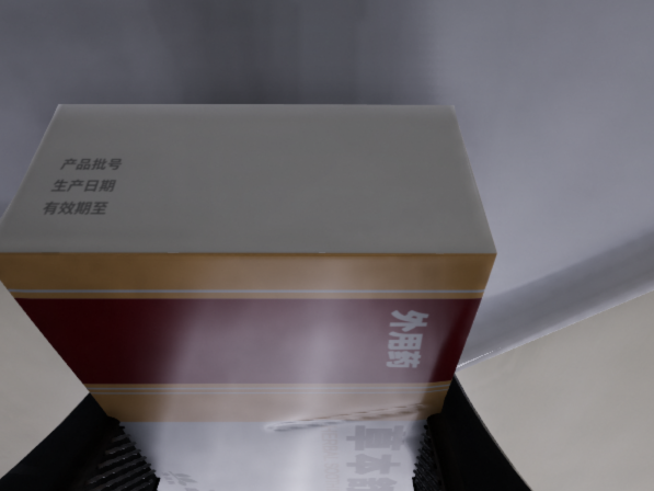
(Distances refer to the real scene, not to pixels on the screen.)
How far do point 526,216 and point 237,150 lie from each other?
103mm

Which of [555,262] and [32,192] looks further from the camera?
[555,262]

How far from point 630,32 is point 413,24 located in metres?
0.045

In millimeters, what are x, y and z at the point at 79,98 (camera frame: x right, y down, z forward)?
(-53, -31, 117)

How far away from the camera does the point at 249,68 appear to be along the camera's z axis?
4.45 inches

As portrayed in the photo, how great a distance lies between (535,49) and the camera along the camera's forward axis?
111mm

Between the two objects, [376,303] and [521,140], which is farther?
[521,140]

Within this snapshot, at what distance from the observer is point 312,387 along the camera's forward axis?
84mm

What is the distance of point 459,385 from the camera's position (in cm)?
9.7

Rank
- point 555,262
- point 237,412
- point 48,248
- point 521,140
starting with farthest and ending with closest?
point 555,262
point 521,140
point 237,412
point 48,248

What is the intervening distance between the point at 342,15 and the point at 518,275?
0.104 meters

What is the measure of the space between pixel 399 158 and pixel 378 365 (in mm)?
30

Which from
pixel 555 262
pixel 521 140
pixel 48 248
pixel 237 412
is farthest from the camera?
pixel 555 262

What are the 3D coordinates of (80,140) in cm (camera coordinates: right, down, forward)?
(-3.4, -1.4, 7.5)

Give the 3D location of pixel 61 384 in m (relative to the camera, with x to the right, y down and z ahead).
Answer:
(-0.108, 0.057, 0.221)

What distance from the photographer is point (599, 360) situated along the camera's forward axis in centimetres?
22.7

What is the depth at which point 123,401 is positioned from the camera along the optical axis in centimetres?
8.8

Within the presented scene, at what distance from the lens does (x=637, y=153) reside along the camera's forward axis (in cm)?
13.3

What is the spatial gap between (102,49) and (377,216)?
0.076 meters

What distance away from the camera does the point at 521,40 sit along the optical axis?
0.110 m

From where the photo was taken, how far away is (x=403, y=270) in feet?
0.209

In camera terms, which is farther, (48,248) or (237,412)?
(237,412)

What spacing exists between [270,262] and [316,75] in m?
0.064
